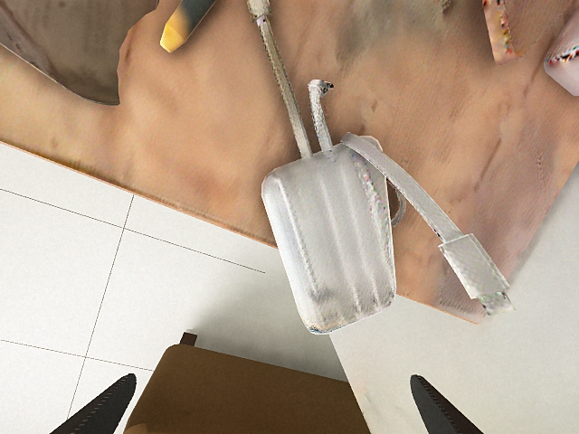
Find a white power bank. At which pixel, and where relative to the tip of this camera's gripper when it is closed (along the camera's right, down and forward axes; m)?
(324, 247), offset (0.023, -0.035, 0.040)

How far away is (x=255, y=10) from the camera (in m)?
0.108

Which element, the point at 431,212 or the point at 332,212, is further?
the point at 332,212

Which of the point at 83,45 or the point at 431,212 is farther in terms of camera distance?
the point at 83,45

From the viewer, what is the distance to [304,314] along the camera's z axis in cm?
13.3

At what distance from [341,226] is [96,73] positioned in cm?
13.2

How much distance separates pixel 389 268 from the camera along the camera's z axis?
0.132 metres

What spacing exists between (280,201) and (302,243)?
25 millimetres

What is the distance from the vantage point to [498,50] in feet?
0.386

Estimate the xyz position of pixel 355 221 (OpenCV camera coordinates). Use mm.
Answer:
(34, 2, 122)

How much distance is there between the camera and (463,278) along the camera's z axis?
0.066 meters

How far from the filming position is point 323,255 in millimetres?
124

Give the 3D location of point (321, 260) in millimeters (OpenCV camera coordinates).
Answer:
(17, 23, 124)

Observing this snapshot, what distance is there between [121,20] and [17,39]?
40 mm

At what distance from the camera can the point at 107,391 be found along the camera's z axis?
0.221 feet

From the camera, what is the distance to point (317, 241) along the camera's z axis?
0.121 meters

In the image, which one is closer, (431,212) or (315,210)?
(431,212)

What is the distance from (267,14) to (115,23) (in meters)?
0.066
